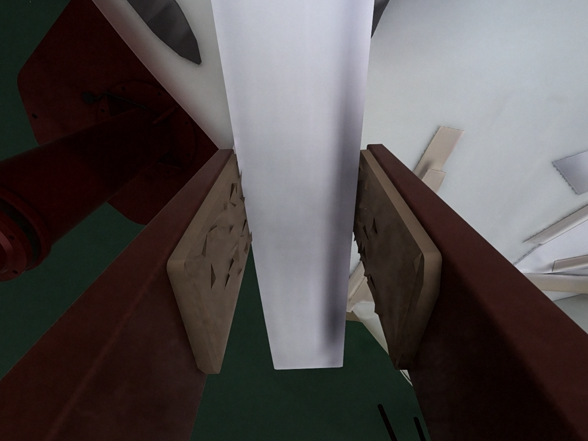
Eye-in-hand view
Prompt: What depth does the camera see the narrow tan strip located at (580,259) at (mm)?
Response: around 280 millimeters

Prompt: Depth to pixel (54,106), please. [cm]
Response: around 72.9 centimeters

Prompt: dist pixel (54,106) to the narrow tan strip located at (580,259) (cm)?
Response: around 106.7 centimeters

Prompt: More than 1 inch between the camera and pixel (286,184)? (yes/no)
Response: yes

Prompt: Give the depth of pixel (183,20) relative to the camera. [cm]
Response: around 18.1 centimeters

